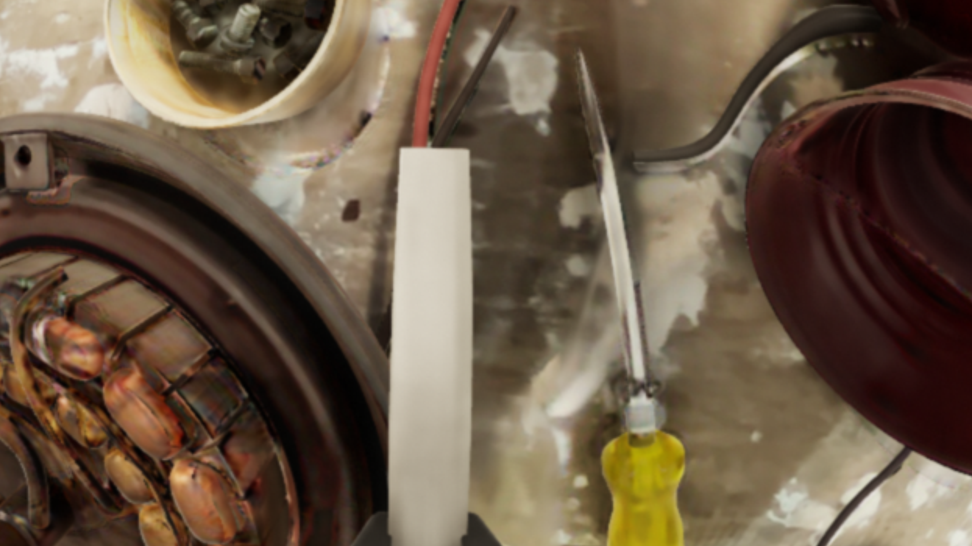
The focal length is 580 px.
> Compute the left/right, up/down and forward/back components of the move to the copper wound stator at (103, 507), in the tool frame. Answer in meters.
In the end effector's own frame, reaching the copper wound stator at (103, 507) takes a move of 0.079 meters left, 0.026 meters down and 0.030 meters forward.
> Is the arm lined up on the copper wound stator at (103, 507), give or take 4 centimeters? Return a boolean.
False
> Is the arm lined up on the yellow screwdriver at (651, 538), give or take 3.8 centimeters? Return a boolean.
False
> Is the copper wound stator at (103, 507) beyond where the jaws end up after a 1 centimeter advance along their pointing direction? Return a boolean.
True
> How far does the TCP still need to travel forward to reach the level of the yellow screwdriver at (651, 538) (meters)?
The yellow screwdriver at (651, 538) lies ahead of the gripper tips, along the gripper axis, by 0.048 meters.
